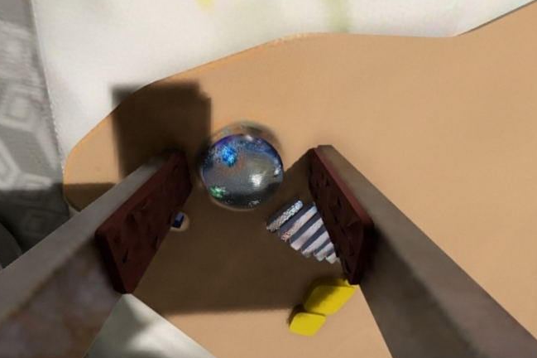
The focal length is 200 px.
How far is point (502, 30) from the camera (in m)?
0.061
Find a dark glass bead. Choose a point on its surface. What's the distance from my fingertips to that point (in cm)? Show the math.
Where the fingertips would meet: at (249, 169), depth: about 7.5 cm
Dark glass bead: at (242, 181), depth: about 6.4 cm
Ahead = object depth - fingertip depth = 6.4 - 7.5 = -1.1 cm
Right of the fingertips: about -0.1 cm
Down from the fingertips: about 0.3 cm
Distance = sqrt(ahead^2 + right^2 + down^2) = sqrt((-1.1)^2 + (-0.1)^2 + 0.3^2) = 1.1 cm
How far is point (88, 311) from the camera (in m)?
0.033
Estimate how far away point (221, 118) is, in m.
0.068
